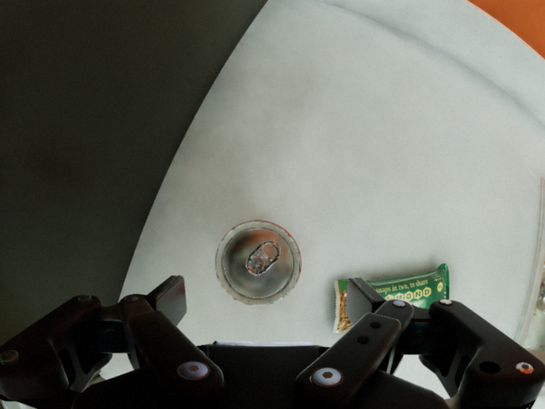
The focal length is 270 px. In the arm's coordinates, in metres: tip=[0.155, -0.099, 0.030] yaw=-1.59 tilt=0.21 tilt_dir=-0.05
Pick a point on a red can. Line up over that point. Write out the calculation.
Red can: pixel (272, 261)
Going straight down, the gripper lands at: (266, 285)
Offset right in the image ≈ 0.004 m
Offset up in the image ≈ 0.015 m
Image right, in the arm's axes = (cos(yaw), sin(yaw)) = (cos(-1.59), sin(-1.59)) = (-0.019, -1.000)
Image up, in the arm's axes = (-sin(yaw), cos(yaw)) = (1.000, -0.019)
Move = offset right × image right + offset up × image up = 0.004 × (-0.019, -1.000) + 0.015 × (1.000, -0.019) = (0.015, -0.004) m
Goal = tip + move = (0.155, -0.099) + (0.015, -0.004) = (0.170, -0.103) m
Distance to move = √(0.015² + (-0.004)²) = 0.016 m
Already lined up (within 0.02 m)? 0.016 < 0.02, so yes
